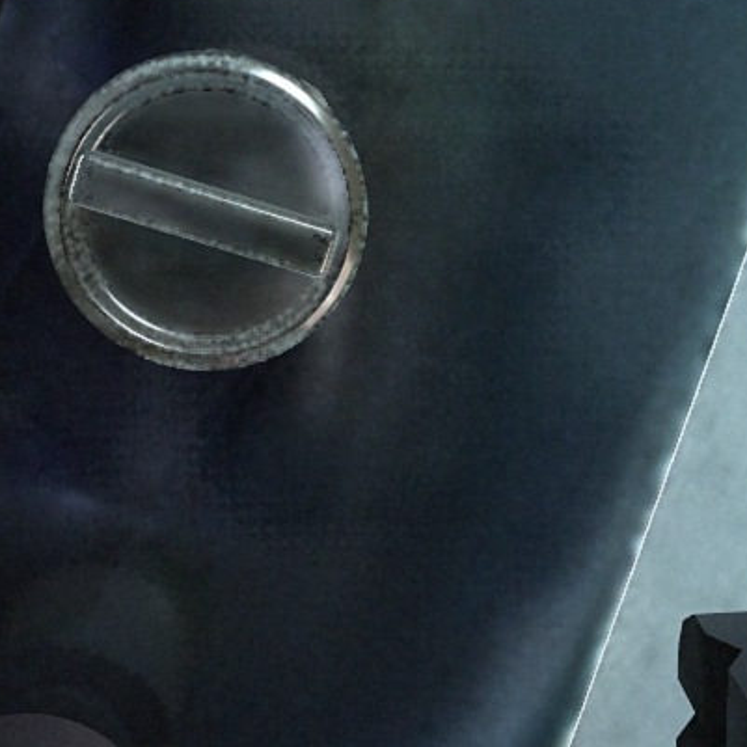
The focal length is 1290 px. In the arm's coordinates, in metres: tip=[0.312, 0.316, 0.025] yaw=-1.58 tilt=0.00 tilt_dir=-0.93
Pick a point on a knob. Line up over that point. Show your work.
Knob: pixel (189, 177)
Going straight down, the gripper lands at: (295, 321)
Error right in the picture ≈ -0.012 m
Error up in the picture ≈ 0.029 m
Picture right, in the arm's axes = (cos(yaw), sin(yaw)) = (cos(-1.58), sin(-1.58)) = (-0.009, -1.000)
Picture up, in the arm's axes = (-sin(yaw), cos(yaw)) = (1.000, -0.009)
Move = error right × picture right + error up × picture up = -0.012 × (-0.009, -1.000) + 0.029 × (1.000, -0.009) = (0.029, 0.012) m
Goal = tip + move = (0.312, 0.316) + (0.029, 0.012) = (0.341, 0.328) m
Distance to move = √(0.029² + 0.012²) = 0.031 m
Lined up already (within 0.02 m)? 0.031 ≥ 0.02, so no
